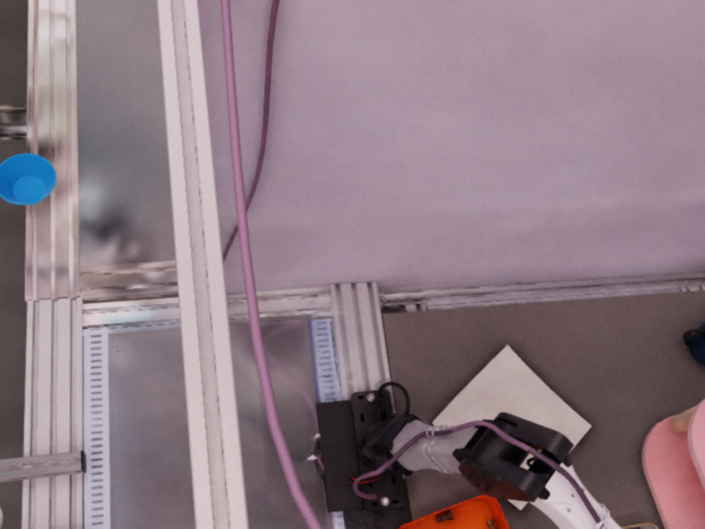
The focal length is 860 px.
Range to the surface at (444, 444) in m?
about 1.19 meters

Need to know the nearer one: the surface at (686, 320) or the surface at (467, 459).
the surface at (467, 459)

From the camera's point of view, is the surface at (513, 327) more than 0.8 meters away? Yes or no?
yes

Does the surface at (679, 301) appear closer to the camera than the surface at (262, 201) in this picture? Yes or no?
no

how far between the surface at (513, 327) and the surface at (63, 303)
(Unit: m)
about 0.80 meters

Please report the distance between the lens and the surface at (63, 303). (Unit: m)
about 1.50 meters

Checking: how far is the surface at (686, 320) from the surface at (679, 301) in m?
about 0.04 meters

